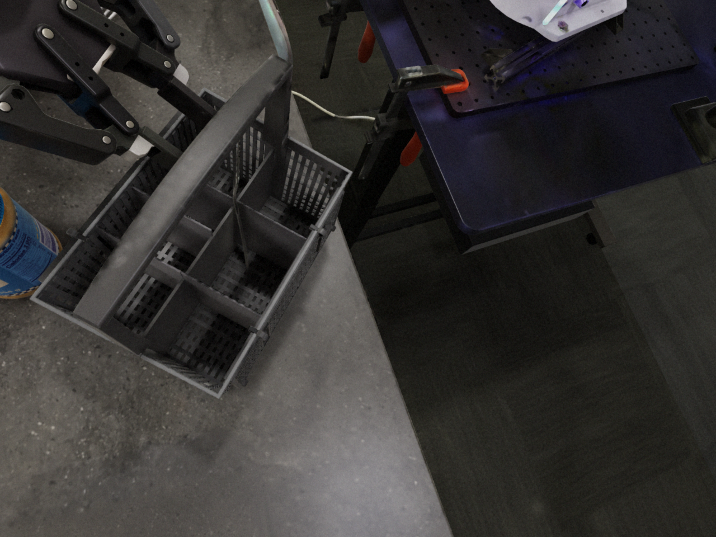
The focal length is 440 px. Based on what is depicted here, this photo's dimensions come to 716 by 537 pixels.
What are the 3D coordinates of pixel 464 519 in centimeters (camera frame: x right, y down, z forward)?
(32.5, 77.1, 136.1)

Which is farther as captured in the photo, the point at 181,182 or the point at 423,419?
the point at 423,419

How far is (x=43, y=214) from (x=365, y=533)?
43.6cm

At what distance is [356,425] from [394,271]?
3.685 feet

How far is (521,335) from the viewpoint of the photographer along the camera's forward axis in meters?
1.587

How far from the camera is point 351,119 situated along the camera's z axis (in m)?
1.690

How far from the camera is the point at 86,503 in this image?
375 millimetres

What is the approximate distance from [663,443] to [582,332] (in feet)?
1.552

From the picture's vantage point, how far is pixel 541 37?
600 mm

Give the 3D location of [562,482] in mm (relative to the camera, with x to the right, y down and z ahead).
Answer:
(675, 706, 1464)

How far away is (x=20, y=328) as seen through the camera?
15.79 inches

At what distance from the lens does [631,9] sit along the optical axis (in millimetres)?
698

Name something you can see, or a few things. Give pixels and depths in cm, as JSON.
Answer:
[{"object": "grey cutlery basket", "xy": [166, 212], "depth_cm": 24.5}, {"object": "fork", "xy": [235, 188], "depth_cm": 33.7}]

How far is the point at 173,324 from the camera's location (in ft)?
1.276

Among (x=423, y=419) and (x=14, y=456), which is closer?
(x=14, y=456)

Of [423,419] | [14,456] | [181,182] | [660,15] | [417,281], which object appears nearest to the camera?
[181,182]

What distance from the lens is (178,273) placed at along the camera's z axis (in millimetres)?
341

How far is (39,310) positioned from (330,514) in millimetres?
328
